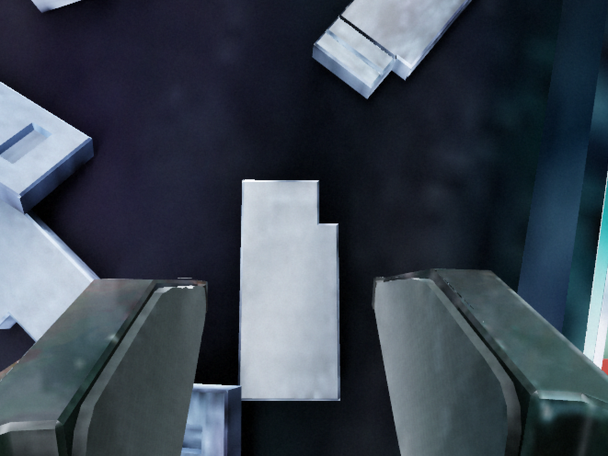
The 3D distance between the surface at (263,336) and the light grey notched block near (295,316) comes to 0.7 cm.
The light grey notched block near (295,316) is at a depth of 9.5 cm.
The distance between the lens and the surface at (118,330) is 4.6 cm.
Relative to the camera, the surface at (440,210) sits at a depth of 10.6 cm.
